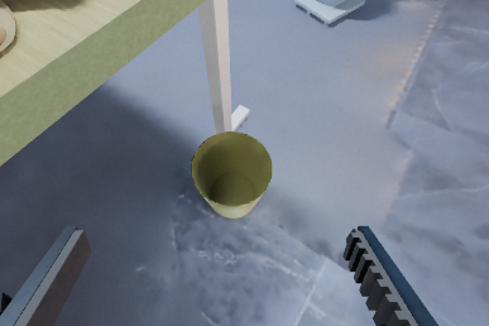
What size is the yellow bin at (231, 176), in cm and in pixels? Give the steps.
True size ≈ 21.9 cm
Edges: (203, 142), (259, 198)
Size in pixels = sqrt((259 - 203)^2 + (198 - 142)^2) = 79 px
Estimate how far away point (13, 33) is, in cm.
20.3
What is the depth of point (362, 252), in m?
0.080
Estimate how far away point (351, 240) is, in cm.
8.4
